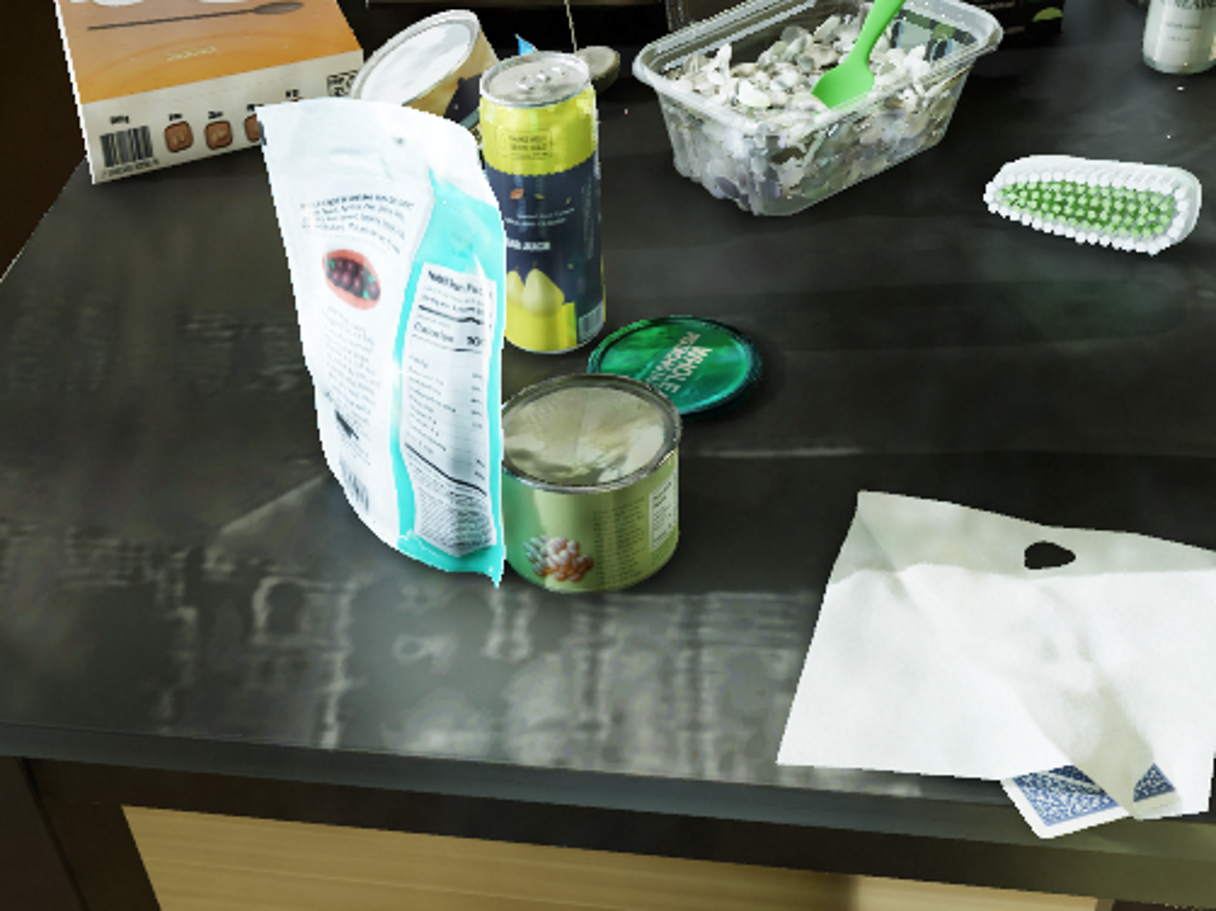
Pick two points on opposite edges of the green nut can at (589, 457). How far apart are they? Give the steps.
Real size ≈ 10.5 cm
Opposite edges: (586, 593), (591, 373)
Size in the image = √((591 - 586)² + (593 - 373)²) = 220 px
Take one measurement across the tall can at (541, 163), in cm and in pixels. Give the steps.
Real size ≈ 15.0 cm
Opposite edges: (534, 53), (554, 353)
Size in the image = √((554 - 534)² + (353 - 53)²) = 301 px
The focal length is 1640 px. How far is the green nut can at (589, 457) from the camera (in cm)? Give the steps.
Distance = focal length · real size / size in the image = 1640 · 10.5 / 220 = 78.3 cm
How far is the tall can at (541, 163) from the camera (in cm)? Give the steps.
Distance = focal length · real size / size in the image = 1640 · 15.0 / 301 = 81.7 cm
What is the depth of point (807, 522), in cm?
76.3
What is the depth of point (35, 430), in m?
0.902
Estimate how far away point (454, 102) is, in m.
0.918
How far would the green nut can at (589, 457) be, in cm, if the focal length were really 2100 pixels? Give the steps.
Distance = focal length · real size / size in the image = 2100 · 10.5 / 220 = 100.2 cm
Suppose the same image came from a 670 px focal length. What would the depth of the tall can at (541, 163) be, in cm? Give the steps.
Distance = focal length · real size / size in the image = 670 · 15.0 / 301 = 33.4 cm
